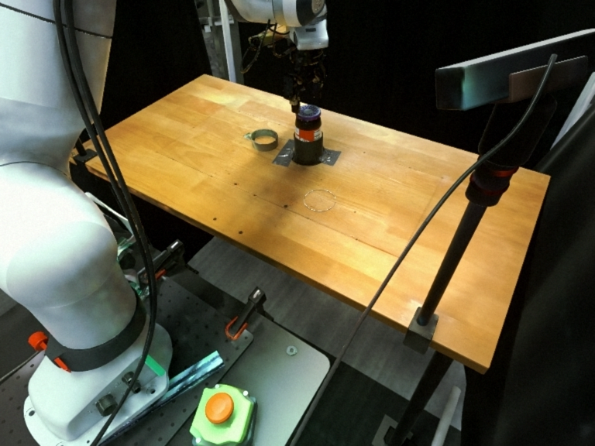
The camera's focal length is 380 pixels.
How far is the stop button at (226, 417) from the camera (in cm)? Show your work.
Physical size ≈ 9.3 cm
Opposite edges: (196, 413), (255, 421)
Apparent size = √((255 - 196)² + (421 - 413)²) = 60 px
Distance = focal length × physical size / apparent size = 380 × 9.3 / 60 = 58.9 cm
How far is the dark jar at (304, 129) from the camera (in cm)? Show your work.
Physical size ≈ 6.8 cm
Opposite edges: (295, 129), (321, 129)
Apparent size = 321 - 295 = 26 px
Distance = focal length × physical size / apparent size = 380 × 6.8 / 26 = 99.4 cm
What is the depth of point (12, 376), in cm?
66.3
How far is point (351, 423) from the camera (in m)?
1.38
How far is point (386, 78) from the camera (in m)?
1.42
